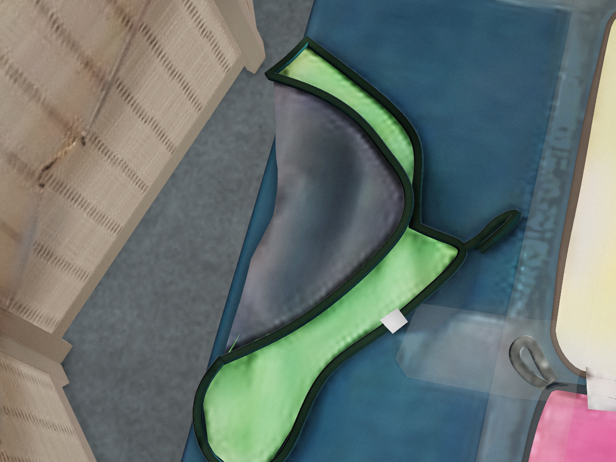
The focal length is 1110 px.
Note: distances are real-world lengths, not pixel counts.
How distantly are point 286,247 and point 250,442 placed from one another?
13.5 centimetres

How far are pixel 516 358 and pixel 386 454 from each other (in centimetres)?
10.8

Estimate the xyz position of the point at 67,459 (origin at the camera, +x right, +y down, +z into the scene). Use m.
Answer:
(-0.297, 0.283, 1.366)

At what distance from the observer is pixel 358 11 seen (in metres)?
0.837

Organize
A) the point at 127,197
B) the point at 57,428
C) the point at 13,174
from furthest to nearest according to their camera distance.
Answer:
the point at 127,197 > the point at 57,428 > the point at 13,174

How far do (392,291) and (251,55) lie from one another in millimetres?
905

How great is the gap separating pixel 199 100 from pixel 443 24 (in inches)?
29.89

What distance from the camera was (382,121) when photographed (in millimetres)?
801

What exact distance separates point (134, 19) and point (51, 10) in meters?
0.165

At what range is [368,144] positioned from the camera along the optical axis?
78.6 centimetres

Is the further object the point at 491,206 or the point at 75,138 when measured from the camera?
the point at 75,138

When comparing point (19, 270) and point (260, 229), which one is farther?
point (19, 270)

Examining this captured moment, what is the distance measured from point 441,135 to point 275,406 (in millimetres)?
227

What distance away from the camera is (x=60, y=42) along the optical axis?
3.841ft

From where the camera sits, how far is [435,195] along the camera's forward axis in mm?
787

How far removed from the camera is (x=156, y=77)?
4.575ft

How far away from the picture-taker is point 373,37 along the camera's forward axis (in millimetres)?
829

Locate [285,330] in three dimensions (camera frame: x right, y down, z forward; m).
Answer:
(-0.015, 0.068, 0.756)

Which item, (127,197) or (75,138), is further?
(127,197)

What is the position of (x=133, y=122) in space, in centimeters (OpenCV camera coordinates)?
(-22.2, -13.7, 140.3)

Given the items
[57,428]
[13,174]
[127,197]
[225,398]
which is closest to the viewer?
[225,398]

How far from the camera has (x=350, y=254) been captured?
0.761 m

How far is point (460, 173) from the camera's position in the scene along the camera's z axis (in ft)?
2.589
